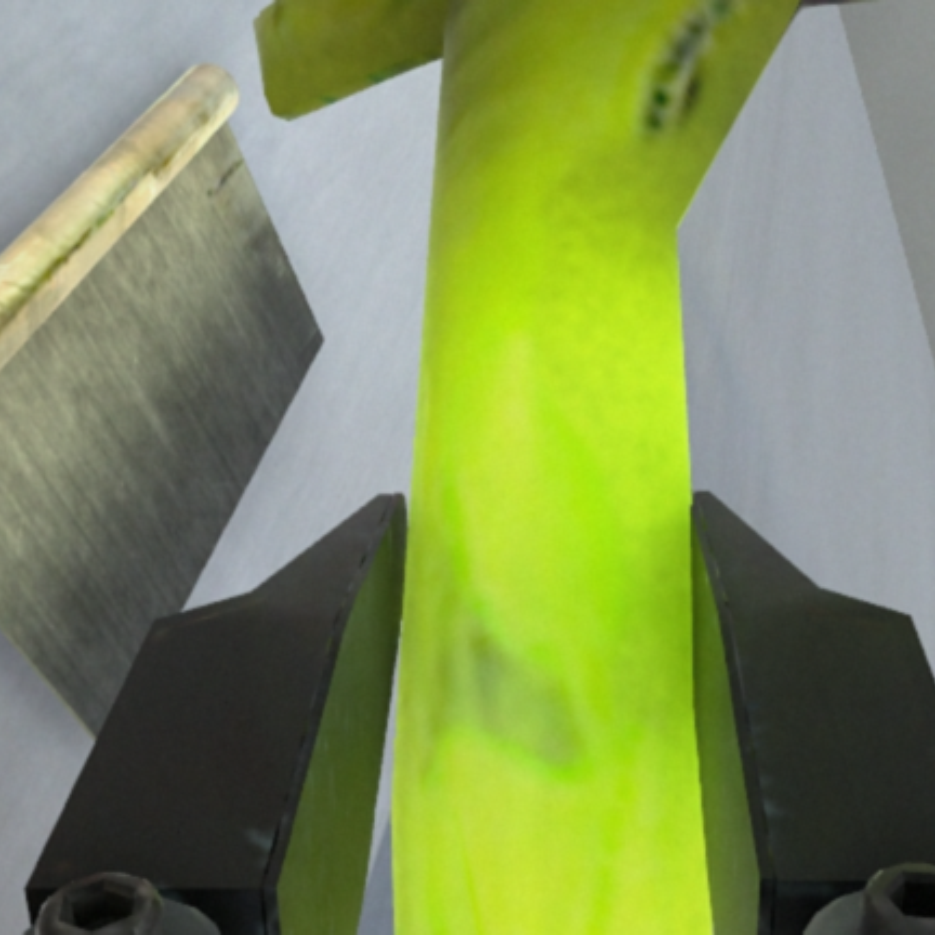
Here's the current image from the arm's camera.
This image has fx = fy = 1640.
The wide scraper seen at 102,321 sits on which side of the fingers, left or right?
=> Left
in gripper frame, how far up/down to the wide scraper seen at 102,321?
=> 3 in down
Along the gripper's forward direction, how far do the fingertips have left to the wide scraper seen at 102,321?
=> About 10 in
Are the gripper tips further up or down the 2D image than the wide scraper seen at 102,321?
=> Down
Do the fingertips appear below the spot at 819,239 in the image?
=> Yes
